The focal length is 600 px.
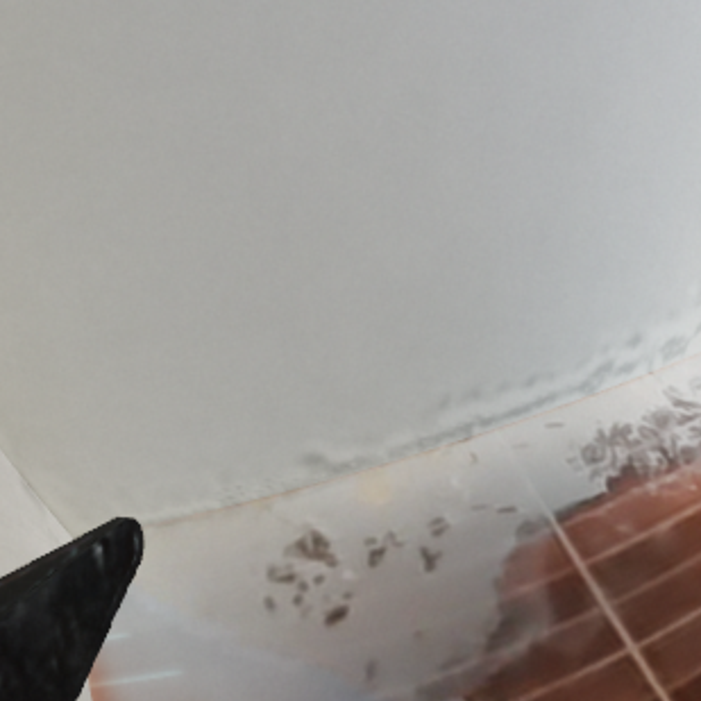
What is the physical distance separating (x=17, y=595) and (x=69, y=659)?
0.040 feet

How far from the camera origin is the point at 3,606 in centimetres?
5.7

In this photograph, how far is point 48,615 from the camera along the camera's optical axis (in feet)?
0.204

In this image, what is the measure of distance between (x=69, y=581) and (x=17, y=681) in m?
0.016

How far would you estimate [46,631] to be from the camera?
0.201 ft

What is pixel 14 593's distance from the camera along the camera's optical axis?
60 mm

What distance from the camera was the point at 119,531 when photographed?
0.264ft

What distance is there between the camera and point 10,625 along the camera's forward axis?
5.5 cm

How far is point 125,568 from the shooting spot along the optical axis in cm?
8.1

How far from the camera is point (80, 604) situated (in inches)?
2.72

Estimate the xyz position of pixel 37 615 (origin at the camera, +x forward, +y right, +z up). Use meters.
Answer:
(0.060, -0.037, -0.032)

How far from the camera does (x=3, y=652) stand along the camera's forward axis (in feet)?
0.175

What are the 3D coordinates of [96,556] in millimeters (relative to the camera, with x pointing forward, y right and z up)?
(74, -35, -28)

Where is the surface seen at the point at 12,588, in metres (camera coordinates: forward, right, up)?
(0.060, -0.041, -0.029)
